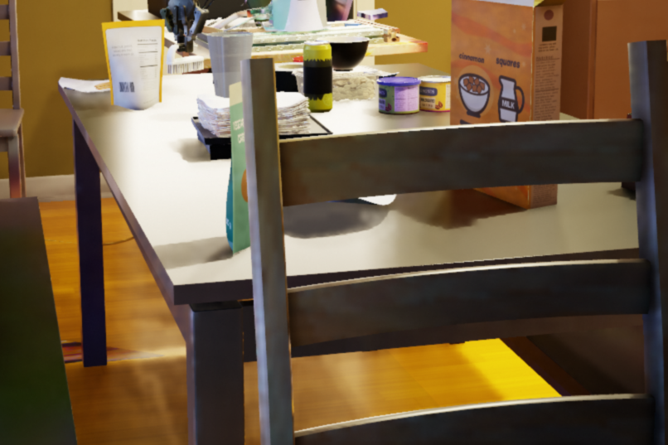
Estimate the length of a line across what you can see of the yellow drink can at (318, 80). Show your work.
Real size ≈ 14.9 cm
Edge pixels: (318, 40), (318, 112)
Size in the image = 112 - 40 = 72 px
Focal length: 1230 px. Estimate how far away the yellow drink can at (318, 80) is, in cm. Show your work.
Distance from the camera = focal length × real size / size in the image = 1230 × 14.9 / 72 = 254.5 cm
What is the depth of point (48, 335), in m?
2.13
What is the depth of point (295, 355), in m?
1.48
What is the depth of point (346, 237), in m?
1.61
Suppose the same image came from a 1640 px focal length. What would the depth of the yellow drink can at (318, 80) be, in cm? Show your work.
Distance from the camera = focal length × real size / size in the image = 1640 × 14.9 / 72 = 339.4 cm
